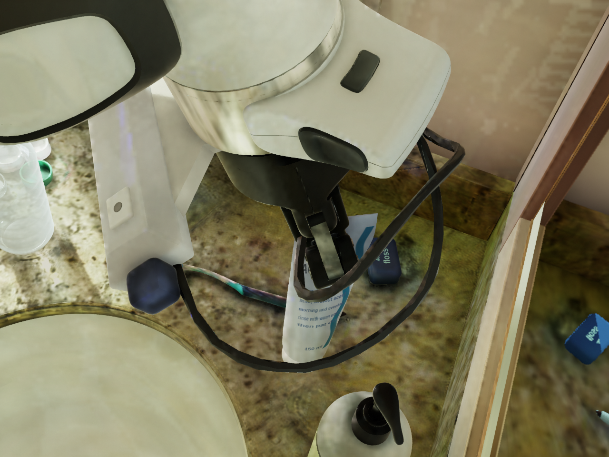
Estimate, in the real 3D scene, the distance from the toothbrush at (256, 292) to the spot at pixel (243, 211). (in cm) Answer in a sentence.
It comes to 10.7 cm.
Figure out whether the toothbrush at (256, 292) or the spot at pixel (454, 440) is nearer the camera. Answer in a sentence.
The spot at pixel (454, 440) sits closer.
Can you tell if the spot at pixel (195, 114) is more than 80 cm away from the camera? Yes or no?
no
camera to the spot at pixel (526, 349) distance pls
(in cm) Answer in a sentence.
It's about 46.9 cm away.
